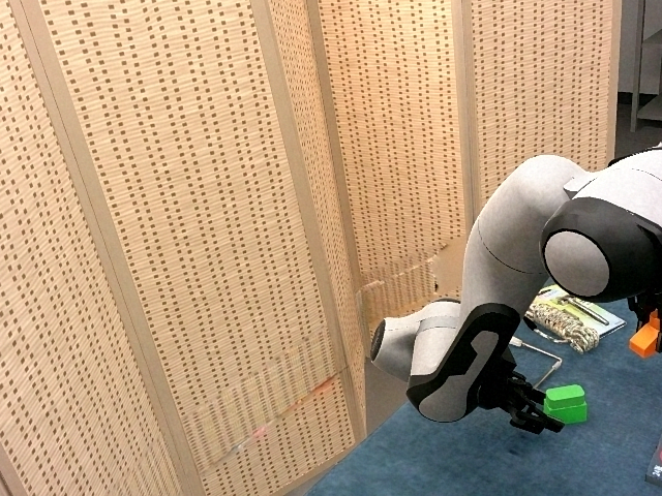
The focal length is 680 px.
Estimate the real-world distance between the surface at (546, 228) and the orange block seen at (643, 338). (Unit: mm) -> around 541 mm
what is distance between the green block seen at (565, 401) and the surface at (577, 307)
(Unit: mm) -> around 331 mm
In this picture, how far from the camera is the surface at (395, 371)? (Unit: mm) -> around 1046 mm
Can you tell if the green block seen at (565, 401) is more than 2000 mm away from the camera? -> no
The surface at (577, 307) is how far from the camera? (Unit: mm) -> around 1402 mm
